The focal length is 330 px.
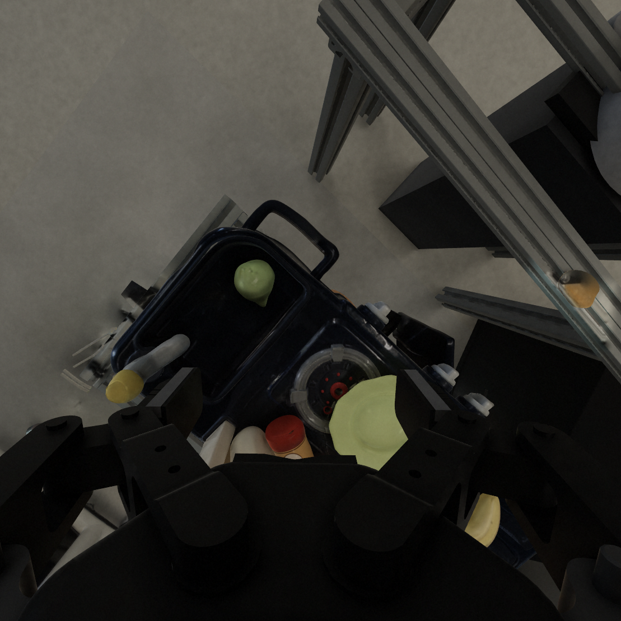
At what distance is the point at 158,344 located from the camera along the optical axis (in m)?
0.287

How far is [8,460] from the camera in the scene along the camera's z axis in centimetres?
7.5

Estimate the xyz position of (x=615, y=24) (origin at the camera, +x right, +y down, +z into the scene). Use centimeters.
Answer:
(22.4, -21.1, 26.0)

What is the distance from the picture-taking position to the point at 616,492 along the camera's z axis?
0.236ft

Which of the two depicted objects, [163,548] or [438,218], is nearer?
[163,548]

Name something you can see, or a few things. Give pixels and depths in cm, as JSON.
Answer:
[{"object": "faucet", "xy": [135, 373], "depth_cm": 24.5}, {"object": "green fruit", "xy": [249, 276], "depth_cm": 26.7}]

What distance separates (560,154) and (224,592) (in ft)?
1.257

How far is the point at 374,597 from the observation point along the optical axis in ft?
0.159

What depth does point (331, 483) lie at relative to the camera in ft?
0.238

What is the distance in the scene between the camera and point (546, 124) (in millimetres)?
287

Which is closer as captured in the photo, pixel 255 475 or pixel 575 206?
pixel 255 475

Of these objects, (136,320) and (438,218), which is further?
(438,218)

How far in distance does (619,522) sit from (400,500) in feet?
0.142

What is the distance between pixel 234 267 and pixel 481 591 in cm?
28.0

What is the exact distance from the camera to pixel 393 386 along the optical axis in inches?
11.25

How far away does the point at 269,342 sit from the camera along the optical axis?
0.942ft

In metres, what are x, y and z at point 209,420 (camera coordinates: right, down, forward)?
(-0.095, 0.104, 0.300)
